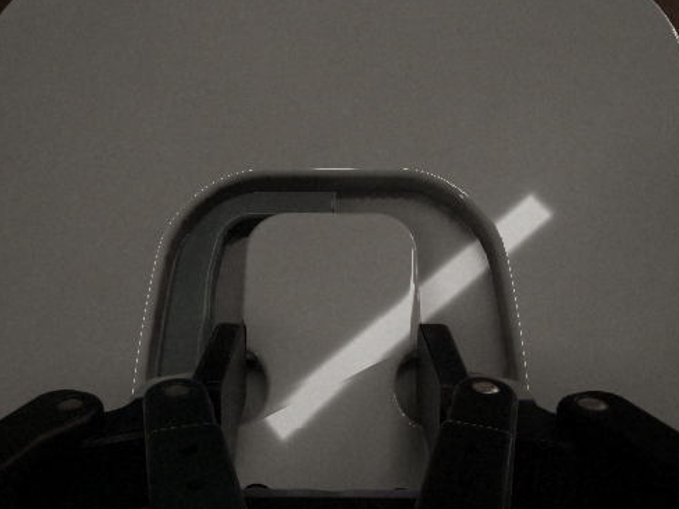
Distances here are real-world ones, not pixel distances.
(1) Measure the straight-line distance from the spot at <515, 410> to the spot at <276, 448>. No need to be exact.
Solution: Approx. 7 centimetres
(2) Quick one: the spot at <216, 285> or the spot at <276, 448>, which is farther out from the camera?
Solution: The spot at <216, 285>
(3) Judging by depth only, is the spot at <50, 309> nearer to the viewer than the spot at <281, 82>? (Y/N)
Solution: Y
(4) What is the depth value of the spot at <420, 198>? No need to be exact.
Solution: Approx. 20 centimetres
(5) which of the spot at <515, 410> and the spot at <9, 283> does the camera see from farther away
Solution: The spot at <9, 283>
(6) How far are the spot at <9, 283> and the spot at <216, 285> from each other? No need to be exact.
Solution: Approx. 6 centimetres
